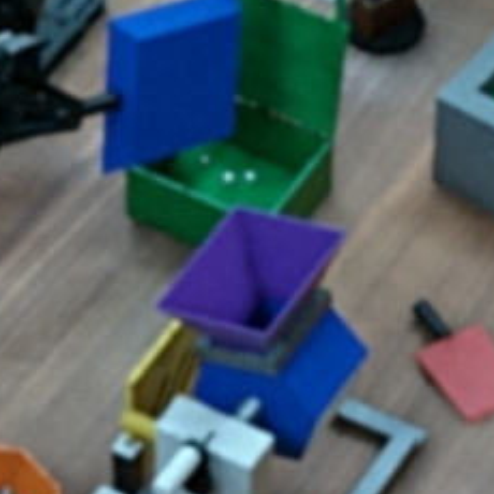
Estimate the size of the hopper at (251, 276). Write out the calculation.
Physical span ~ 13.0 cm
Endpoints: (206, 336), (296, 219)
Span in the image = sqrt((296 - 206)**2 + (336 - 219)**2) = 148 px
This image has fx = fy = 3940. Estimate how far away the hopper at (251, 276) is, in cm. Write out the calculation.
Distance from the camera = focal length * physical span / span in the image = 3940 * 13.0 / 148 = 346.1 cm
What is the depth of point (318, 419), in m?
3.34
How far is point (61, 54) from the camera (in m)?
3.84
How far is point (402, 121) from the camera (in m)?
3.81
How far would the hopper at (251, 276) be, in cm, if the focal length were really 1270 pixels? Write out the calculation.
Distance from the camera = focal length * physical span / span in the image = 1270 * 13.0 / 148 = 111.6 cm
